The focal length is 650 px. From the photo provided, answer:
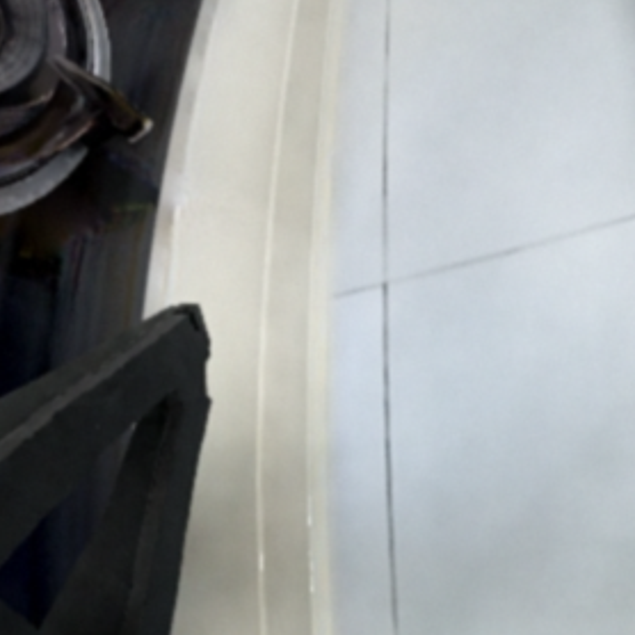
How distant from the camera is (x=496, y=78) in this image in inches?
15.61

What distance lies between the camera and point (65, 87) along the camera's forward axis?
0.37 meters

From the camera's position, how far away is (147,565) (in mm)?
92

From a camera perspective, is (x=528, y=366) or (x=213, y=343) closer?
(x=528, y=366)

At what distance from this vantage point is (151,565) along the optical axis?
0.300 ft

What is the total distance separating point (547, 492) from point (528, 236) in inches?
5.80

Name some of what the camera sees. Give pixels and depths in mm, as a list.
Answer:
- gas hob (85, 122): 336 mm

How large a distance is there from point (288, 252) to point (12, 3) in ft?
0.85

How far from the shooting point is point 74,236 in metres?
0.37

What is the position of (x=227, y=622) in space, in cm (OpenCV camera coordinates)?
(-6.8, 20.4, 40.3)

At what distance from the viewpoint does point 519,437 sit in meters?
0.34

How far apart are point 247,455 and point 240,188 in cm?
19.6

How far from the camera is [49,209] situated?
0.35m

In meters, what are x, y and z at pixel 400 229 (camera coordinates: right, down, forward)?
(0.056, -0.059, 0.429)

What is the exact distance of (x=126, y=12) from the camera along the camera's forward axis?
0.41 m

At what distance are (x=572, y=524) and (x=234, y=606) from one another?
0.752 ft
